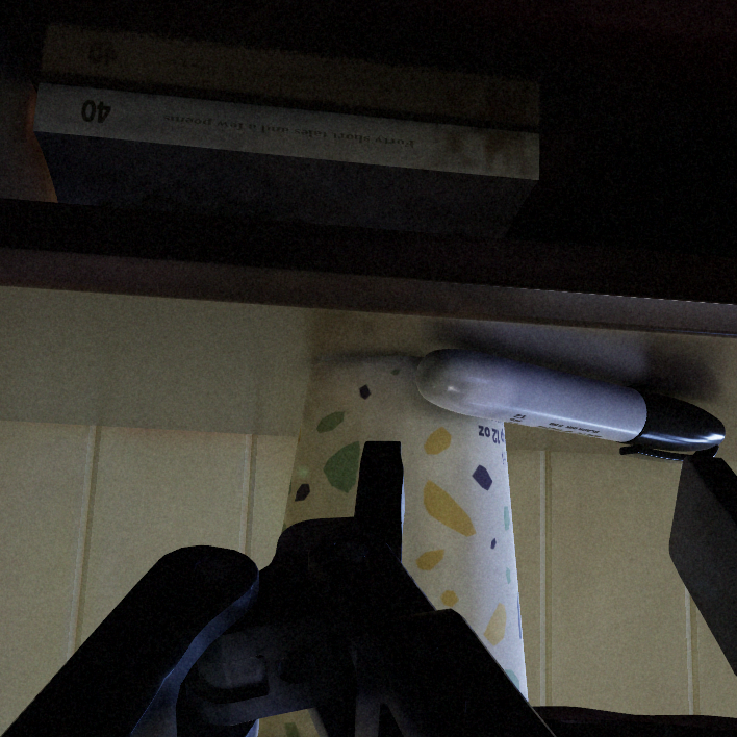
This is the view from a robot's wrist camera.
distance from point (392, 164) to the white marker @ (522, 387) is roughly 14.7 cm
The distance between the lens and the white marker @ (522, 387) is 24.2 cm.
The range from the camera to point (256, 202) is 38.9 cm.
